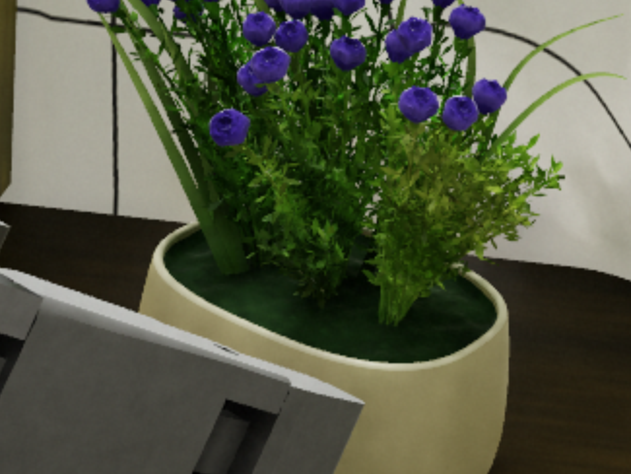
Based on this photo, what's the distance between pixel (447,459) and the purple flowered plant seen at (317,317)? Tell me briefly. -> Just about 5.5 cm.
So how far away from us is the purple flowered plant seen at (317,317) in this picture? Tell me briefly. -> Depth: 42.5 cm.
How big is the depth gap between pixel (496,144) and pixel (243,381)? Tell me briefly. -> Depth difference is 9.9 cm.
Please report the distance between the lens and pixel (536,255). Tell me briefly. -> Maybe 61.7 cm.
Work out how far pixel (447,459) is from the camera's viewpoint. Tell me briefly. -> Estimated at 41.5 cm.
